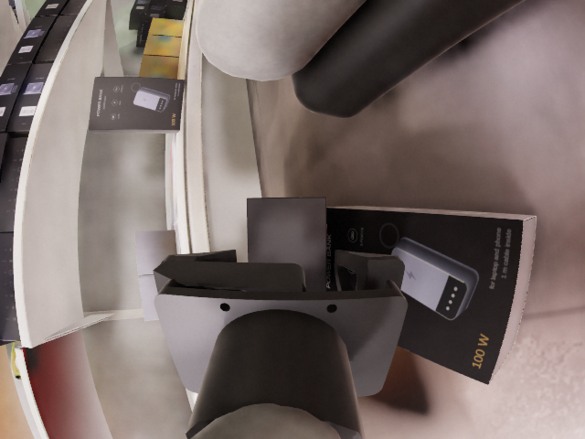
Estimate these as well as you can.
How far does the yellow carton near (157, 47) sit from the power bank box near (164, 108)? approx 359 millimeters
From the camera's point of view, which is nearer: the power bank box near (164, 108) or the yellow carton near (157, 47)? The power bank box sits closer.
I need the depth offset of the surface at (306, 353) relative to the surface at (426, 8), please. That's about -24 millimeters.
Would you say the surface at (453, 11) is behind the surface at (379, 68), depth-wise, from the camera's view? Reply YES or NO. NO
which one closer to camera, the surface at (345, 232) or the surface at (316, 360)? The surface at (316, 360), I think.
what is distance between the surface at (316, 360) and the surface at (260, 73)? approx 162 millimeters
